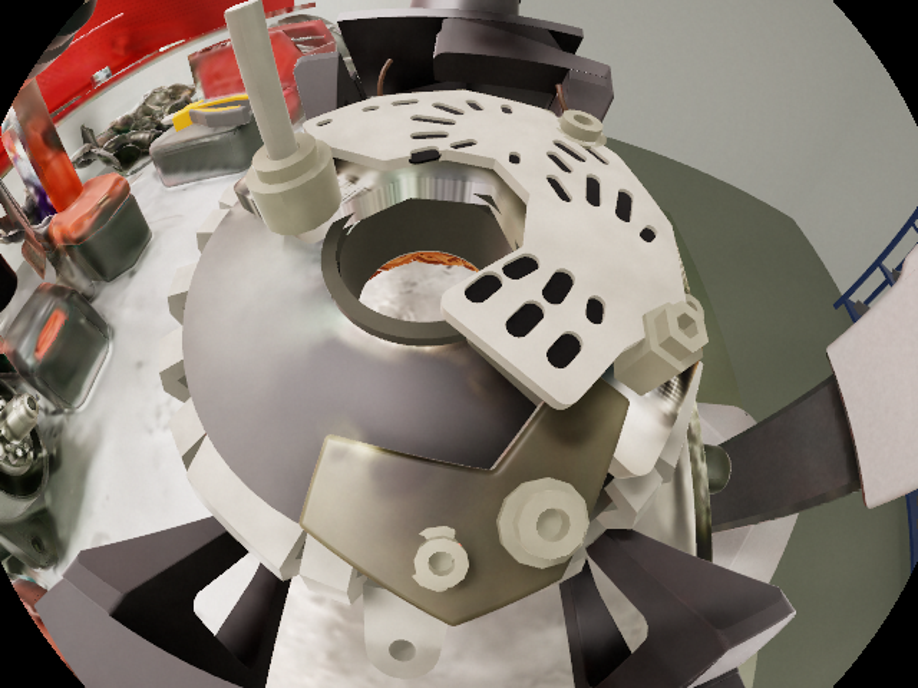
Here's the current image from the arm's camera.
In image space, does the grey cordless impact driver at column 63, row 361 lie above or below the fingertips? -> In the frame, the grey cordless impact driver at column 63, row 361 is above the fingertips.
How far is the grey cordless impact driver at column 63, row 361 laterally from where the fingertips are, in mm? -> Just about 225 millimeters left.
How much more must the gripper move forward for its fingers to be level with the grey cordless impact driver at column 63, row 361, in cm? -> 2.2 centimeters or so.
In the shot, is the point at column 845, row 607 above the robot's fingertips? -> No.
